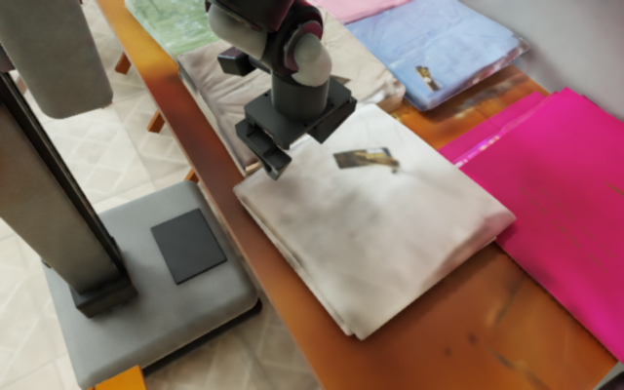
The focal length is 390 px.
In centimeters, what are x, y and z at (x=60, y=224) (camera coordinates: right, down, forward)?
(-46.2, 5.5, 72.4)

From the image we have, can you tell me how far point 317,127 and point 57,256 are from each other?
2.184ft

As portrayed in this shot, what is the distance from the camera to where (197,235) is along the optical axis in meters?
1.140

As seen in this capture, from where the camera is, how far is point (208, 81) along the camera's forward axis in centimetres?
62.9

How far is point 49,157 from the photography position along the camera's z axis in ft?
2.018

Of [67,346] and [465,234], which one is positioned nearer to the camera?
[465,234]

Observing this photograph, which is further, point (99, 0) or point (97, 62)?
point (99, 0)

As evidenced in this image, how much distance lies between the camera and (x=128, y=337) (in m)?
0.969

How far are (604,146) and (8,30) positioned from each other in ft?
2.851

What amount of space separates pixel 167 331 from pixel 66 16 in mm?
776

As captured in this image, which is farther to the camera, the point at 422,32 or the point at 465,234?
the point at 422,32

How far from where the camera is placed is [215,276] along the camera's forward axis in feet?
3.559

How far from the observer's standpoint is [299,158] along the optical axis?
22.34 inches

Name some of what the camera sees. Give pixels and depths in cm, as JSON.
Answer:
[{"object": "pink mailer bag", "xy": [505, 128], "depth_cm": 69.8}, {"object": "wrapped shirt", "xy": [362, 232], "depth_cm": 51.0}]

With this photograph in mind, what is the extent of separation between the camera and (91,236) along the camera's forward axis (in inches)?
31.28

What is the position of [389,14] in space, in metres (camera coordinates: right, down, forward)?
(0.158, -0.369, 0.803)

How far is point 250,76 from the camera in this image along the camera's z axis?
0.644 m

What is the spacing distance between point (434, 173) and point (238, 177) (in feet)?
0.952
